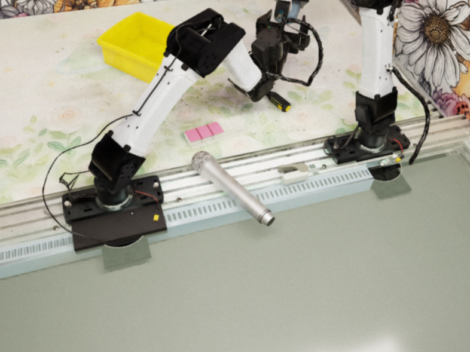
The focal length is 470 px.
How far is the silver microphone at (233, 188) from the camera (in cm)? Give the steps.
Physical span ~ 23.2 cm
Endpoints: (194, 154), (272, 222)
Span in the image = sqrt((272 - 194)**2 + (222 - 154)**2) = 103 px
Distance = focal length * physical span / span in the image = 470 * 23.2 / 103 = 105.9 cm
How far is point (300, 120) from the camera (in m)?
1.207
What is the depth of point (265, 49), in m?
1.048
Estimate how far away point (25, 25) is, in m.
1.394
